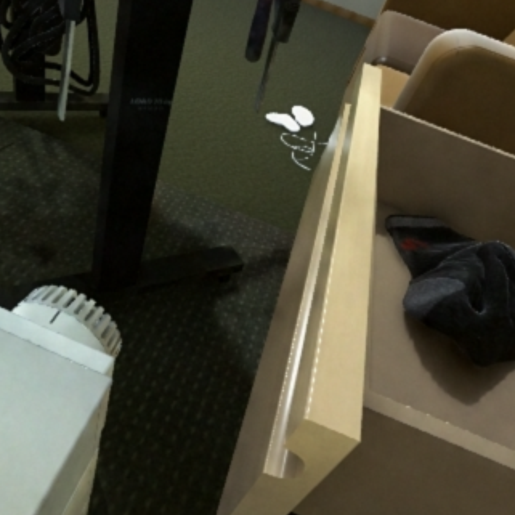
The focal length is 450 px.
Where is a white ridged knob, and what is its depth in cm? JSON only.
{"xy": [111, 345], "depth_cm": 24.2}
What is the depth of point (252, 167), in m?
1.55
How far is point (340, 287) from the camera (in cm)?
18.5
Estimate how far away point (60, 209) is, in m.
1.12
